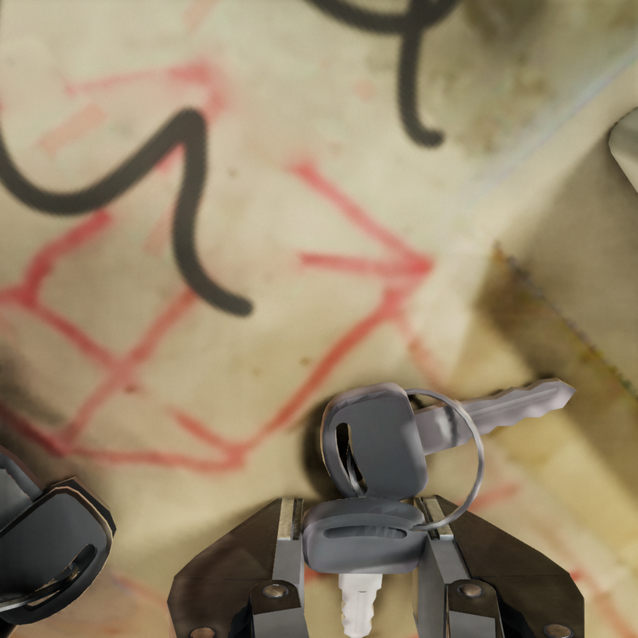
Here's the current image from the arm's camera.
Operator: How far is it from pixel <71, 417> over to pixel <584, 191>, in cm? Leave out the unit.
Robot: 11.5
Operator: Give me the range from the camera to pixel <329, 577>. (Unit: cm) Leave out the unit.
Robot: 16.4
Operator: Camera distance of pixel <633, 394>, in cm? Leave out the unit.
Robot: 14.5
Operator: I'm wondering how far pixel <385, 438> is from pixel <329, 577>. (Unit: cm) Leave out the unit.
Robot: 4.9
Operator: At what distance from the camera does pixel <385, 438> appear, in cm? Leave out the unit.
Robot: 13.7
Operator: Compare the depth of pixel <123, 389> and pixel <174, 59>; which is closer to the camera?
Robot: pixel <174, 59>
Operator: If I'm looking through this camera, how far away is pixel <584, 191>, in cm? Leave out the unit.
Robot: 12.9
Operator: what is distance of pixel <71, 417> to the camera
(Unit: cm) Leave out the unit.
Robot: 14.7
